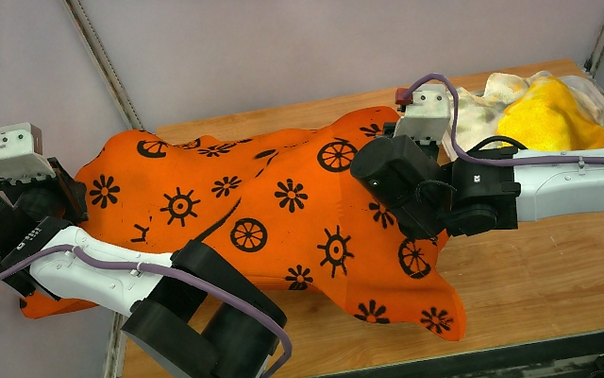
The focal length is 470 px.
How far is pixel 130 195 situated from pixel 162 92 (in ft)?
1.74

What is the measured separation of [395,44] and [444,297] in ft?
2.30

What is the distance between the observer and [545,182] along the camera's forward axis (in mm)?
450

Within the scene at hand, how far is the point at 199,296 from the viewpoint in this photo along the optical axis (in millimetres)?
413

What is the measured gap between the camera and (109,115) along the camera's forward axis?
1122 mm

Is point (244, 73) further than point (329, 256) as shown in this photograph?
Yes

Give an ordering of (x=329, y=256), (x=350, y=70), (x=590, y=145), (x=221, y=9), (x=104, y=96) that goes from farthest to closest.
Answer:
(x=350, y=70)
(x=104, y=96)
(x=221, y=9)
(x=590, y=145)
(x=329, y=256)

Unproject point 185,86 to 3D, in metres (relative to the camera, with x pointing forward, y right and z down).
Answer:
(1.175, -0.292, -0.256)

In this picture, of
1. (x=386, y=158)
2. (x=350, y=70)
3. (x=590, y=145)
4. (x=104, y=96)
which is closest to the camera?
(x=386, y=158)

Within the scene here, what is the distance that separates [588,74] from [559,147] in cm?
47.8

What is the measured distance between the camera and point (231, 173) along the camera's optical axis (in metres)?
0.74

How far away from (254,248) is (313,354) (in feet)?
0.81

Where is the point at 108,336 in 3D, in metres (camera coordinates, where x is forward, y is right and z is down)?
(0.944, -0.390, 0.297)

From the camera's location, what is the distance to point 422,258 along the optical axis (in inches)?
25.95

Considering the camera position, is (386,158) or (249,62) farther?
(249,62)

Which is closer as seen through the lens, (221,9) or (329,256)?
(329,256)

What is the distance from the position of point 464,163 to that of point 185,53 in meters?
0.81

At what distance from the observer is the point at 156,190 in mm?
713

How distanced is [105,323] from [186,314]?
62.0 centimetres

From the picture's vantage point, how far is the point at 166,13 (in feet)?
3.39

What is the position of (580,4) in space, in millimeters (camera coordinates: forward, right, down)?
(1120, 665, -440)

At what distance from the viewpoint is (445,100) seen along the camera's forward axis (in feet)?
1.82

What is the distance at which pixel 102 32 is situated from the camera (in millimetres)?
1050
